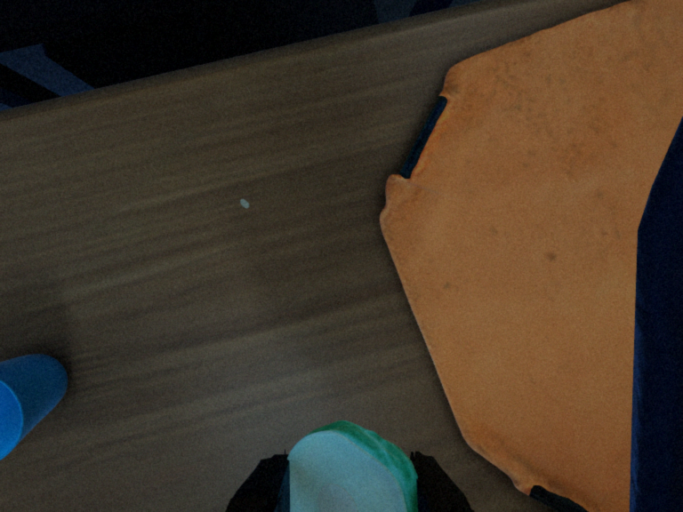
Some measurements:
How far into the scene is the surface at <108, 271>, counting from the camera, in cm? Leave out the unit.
25.8

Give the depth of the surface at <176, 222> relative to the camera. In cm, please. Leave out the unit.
25.9

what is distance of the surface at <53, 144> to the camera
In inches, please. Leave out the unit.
9.9

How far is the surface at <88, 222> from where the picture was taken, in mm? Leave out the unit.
256

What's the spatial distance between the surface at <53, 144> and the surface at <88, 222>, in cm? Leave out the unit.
4.5

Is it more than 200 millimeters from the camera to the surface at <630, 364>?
Yes

